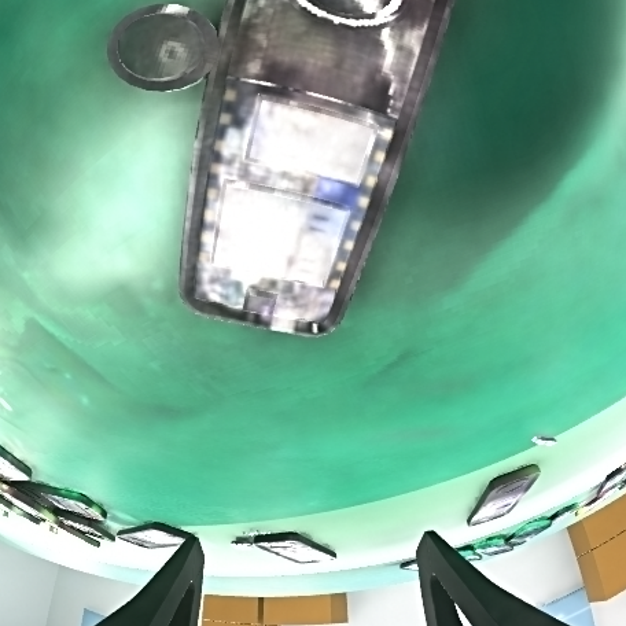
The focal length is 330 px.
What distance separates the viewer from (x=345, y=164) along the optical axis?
70 mm

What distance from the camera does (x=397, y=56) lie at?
0.184ft

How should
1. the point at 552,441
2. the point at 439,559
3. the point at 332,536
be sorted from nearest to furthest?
the point at 439,559 → the point at 552,441 → the point at 332,536

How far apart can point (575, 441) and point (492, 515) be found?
0.112m

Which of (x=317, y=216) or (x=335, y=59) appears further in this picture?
(x=317, y=216)

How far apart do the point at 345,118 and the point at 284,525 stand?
27.2 cm

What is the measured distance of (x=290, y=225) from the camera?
7.8cm

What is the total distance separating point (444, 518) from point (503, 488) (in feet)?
0.264

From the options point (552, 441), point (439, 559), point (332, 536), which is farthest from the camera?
point (332, 536)

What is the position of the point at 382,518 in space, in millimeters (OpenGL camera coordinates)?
(59, -166, -232)

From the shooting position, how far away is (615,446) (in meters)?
0.226

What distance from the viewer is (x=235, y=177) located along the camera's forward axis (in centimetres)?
7.1

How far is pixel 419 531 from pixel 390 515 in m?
0.086

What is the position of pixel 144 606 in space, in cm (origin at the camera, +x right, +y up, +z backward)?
(-3.7, -6.8, -4.9)

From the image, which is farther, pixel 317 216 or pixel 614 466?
pixel 614 466

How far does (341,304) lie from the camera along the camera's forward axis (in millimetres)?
93

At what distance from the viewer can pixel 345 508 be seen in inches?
8.31

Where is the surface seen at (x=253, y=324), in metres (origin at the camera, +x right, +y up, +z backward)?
(-0.017, -0.003, -0.095)

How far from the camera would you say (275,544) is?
0.247 meters

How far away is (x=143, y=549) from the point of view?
330 mm

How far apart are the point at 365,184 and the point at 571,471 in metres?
0.351

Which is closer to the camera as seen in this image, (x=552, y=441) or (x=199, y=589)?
(x=199, y=589)

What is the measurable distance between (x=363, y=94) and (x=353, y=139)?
11 millimetres
